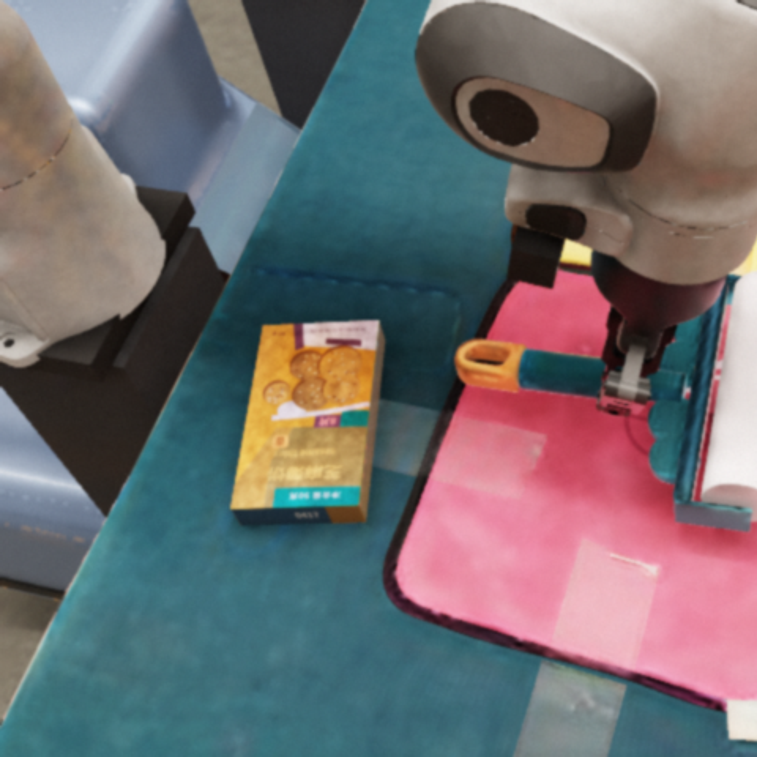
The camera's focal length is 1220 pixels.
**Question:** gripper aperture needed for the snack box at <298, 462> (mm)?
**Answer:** 89 millimeters

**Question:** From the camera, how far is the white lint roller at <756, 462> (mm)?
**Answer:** 700 millimeters

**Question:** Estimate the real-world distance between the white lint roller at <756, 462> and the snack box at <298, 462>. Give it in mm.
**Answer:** 299 millimeters

